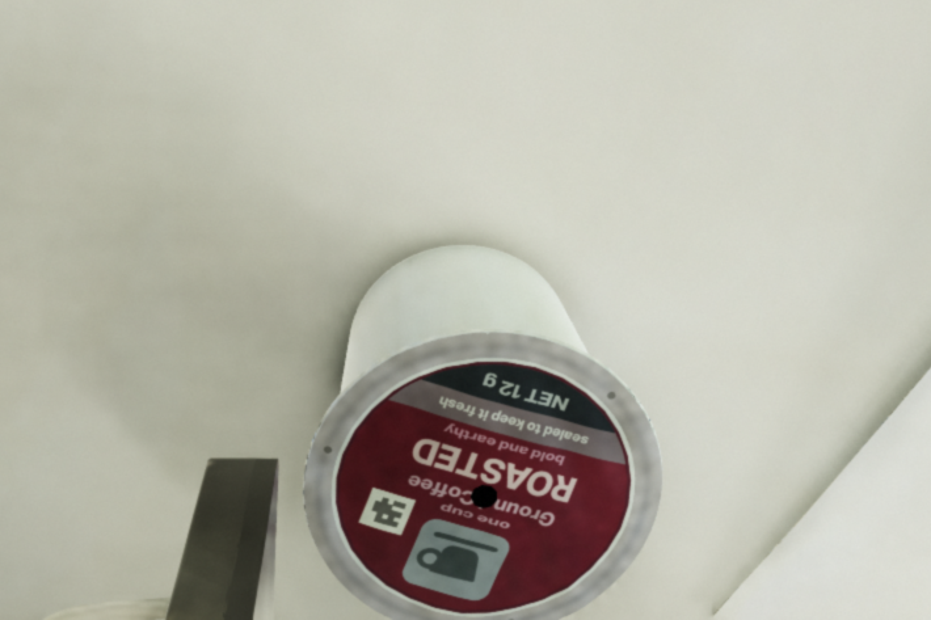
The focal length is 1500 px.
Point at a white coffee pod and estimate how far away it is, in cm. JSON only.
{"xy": [521, 501], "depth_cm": 21.1}
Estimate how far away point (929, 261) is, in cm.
25.0
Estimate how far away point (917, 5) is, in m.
0.234
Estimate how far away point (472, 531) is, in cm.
21.3
